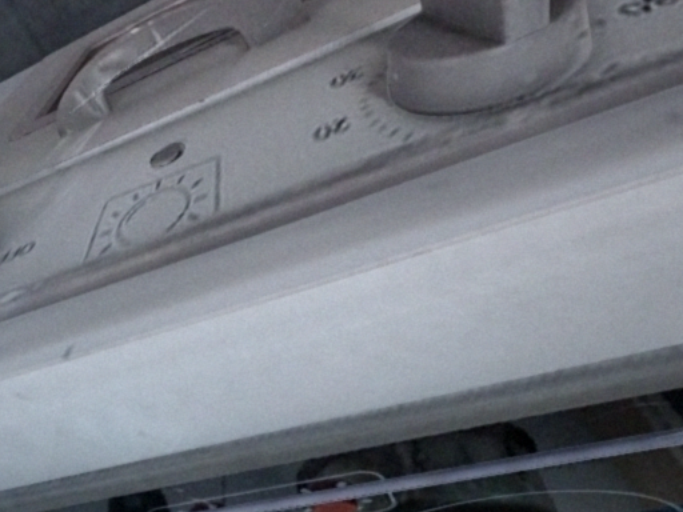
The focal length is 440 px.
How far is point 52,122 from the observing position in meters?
0.201

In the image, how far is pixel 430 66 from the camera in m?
0.107

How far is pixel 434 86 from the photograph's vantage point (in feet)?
0.358

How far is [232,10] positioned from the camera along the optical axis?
171 mm

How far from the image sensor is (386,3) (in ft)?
0.554

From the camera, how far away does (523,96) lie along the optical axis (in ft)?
0.355

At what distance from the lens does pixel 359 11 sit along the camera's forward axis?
0.172 m

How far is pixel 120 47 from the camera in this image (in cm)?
16.5

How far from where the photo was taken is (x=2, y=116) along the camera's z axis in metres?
0.254

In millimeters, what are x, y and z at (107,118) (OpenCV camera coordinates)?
(-110, -65, 178)
